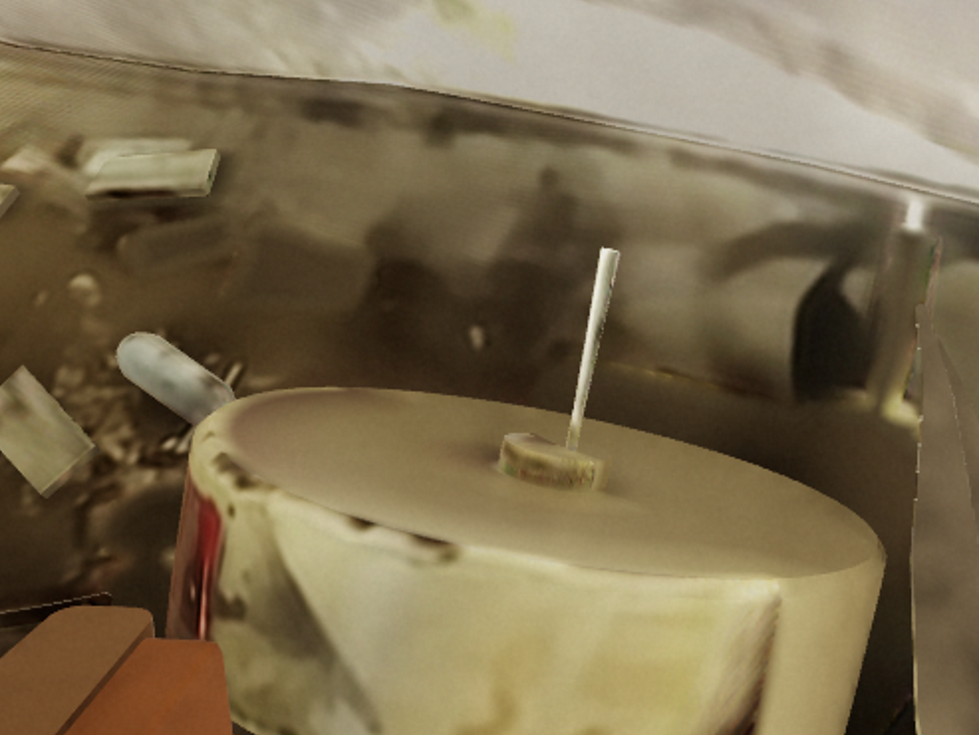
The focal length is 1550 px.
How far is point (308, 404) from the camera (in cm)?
24.2
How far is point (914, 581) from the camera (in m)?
0.216
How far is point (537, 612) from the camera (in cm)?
18.3
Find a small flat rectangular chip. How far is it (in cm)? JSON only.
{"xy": [40, 428], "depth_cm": 30.1}
